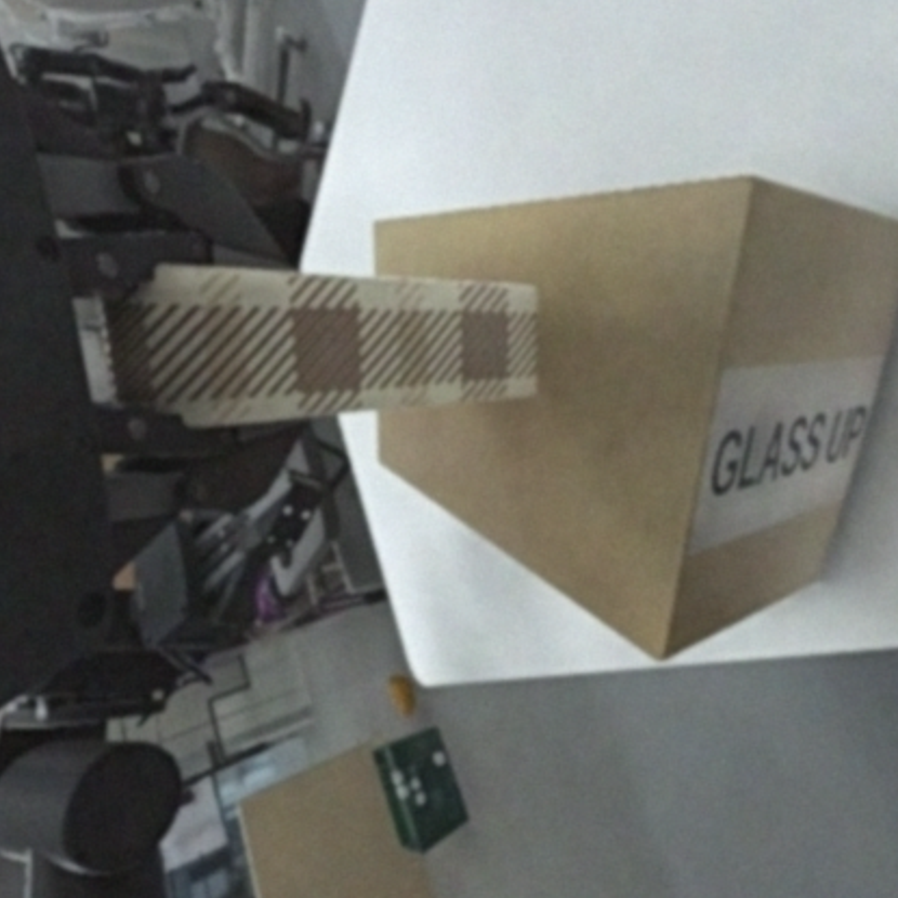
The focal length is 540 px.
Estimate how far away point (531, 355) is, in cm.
15.4
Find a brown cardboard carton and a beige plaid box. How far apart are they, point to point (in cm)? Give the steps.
Brown cardboard carton: pixel (658, 306), depth ≈ 15.3 cm
Beige plaid box: pixel (217, 336), depth ≈ 10.9 cm
Gap in the image plane ≈ 10.5 cm
Depth gap = 15.3 - 10.9 = 4.4 cm
Straight-line distance = √(gap in the image plane² + depth gap²) = √(10.5² + 4.4²) = 11.4 cm
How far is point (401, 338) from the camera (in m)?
0.13
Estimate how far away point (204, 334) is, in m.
0.11
